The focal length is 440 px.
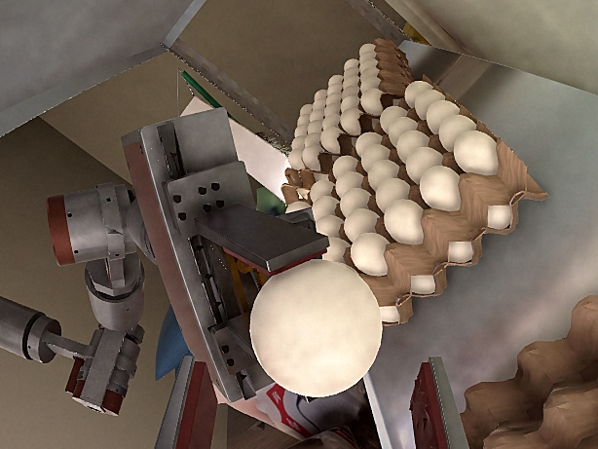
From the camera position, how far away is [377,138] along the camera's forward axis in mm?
577

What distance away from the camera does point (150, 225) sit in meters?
0.25

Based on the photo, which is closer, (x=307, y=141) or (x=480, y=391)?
(x=480, y=391)

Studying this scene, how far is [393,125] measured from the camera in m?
0.52

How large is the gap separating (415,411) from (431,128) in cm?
40.9

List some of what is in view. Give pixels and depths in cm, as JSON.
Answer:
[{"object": "egg trays", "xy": [421, 287], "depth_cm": 41.9}]

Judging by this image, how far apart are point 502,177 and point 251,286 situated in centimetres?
26.6

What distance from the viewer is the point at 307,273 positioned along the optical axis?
0.423 ft

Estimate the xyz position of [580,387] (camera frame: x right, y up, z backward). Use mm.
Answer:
(184, -111, -237)

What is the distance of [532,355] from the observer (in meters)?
0.26

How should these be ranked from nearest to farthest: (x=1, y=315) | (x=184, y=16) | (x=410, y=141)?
(x=410, y=141)
(x=1, y=315)
(x=184, y=16)

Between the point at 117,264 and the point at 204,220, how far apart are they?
27.9cm

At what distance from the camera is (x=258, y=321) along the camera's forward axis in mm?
125

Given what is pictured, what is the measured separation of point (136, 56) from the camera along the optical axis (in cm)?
78.4

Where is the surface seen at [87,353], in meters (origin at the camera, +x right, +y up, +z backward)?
(-0.311, -0.192, -0.581)

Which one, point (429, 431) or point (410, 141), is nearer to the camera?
point (429, 431)

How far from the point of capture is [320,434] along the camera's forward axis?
1.49 m

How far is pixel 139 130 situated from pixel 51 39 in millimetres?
264
